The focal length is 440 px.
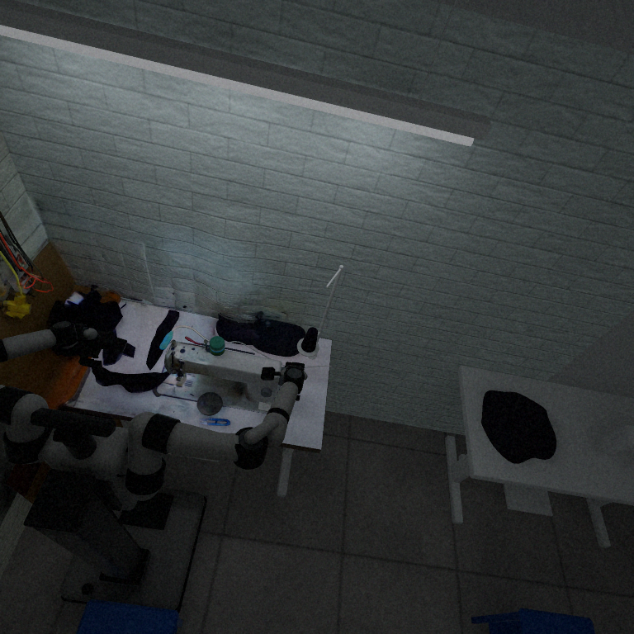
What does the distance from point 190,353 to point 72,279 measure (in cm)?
73.0

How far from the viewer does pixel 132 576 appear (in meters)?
1.701

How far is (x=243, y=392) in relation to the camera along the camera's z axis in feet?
5.815

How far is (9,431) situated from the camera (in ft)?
3.433

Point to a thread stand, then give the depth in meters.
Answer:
(315,352), 1.717 meters

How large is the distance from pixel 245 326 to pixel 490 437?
114.2 cm

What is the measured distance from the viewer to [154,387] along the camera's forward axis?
1711 mm

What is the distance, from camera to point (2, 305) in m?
1.506

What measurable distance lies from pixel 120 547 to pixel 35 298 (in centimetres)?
96.6

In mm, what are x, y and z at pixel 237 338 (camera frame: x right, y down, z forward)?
(-343, 91, 1874)

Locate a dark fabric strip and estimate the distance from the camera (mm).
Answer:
[150,361], 1775 mm

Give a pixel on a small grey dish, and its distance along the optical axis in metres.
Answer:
(206, 401), 1.718 metres

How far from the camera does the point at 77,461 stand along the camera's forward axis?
1.074m

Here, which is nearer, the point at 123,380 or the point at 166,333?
the point at 123,380

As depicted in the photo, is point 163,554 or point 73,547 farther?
point 163,554

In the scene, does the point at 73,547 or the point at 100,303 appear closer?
the point at 73,547

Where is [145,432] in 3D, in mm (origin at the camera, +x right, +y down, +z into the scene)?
(-413, 280, 1050)

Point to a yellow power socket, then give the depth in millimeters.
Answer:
[18, 306], 1496 millimeters

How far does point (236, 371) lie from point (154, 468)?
1.745 ft

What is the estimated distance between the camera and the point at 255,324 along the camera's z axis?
1.911m

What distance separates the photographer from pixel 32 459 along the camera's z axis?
3.557 ft
